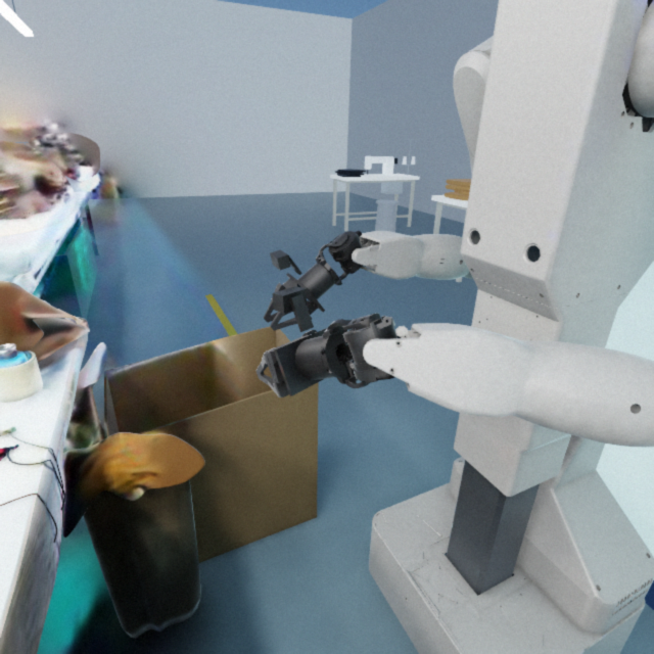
(1) Of the two, the hollow cream-white cylinder near 25,373 and the spot at pixel 555,41, which is closest to the camera?
(a) the hollow cream-white cylinder near 25,373 (b) the spot at pixel 555,41
Solution: (b) the spot at pixel 555,41
(2) Of the two, the spot at pixel 526,176 and the spot at pixel 643,387, which is closest to the camera?
(a) the spot at pixel 643,387 (b) the spot at pixel 526,176
Solution: (a) the spot at pixel 643,387
(3) Of the two, the spot at pixel 261,444 and the spot at pixel 572,604, which is closest to the camera?
(a) the spot at pixel 261,444 (b) the spot at pixel 572,604
Solution: (b) the spot at pixel 572,604
(4) Of the two, the spot at pixel 297,500 and the spot at pixel 539,337, which is closest to the camera?
(a) the spot at pixel 297,500 (b) the spot at pixel 539,337
Solution: (b) the spot at pixel 539,337
(5) Estimate the real-world distance between the spot at pixel 261,444 and the hollow cream-white cylinder near 25,373.
(a) 635 millimeters (b) 441 millimeters
Solution: (a) 635 millimeters
(6) I'd like to know the distance between the spot at pixel 539,337 and the spot at pixel 643,387.
(a) 286 millimeters (b) 1236 millimeters (c) 595 millimeters
Solution: (a) 286 millimeters
(7) Measure the straight-line distance from the spot at pixel 526,176 to the spot at pixel 572,604.
(a) 939 millimeters (b) 606 millimeters (c) 1455 millimeters (d) 391 millimeters
Solution: (a) 939 millimeters
